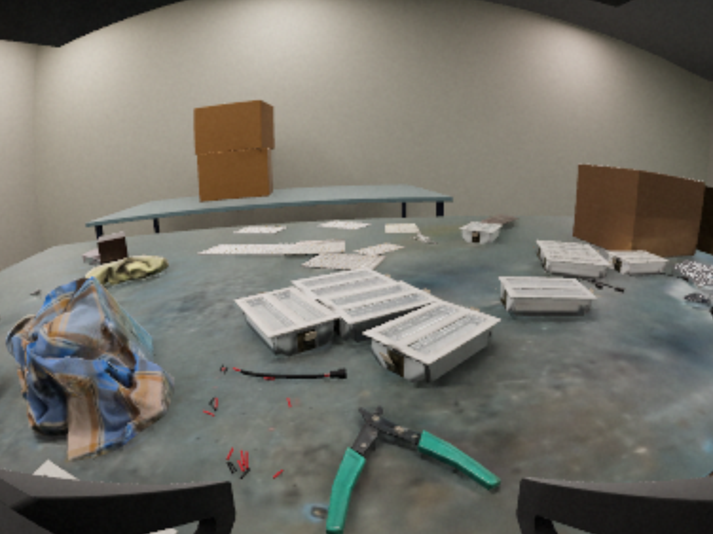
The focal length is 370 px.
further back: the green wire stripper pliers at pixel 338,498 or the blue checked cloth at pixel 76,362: The blue checked cloth
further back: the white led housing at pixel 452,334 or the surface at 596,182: The surface at 596,182
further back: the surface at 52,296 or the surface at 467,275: The surface at 467,275
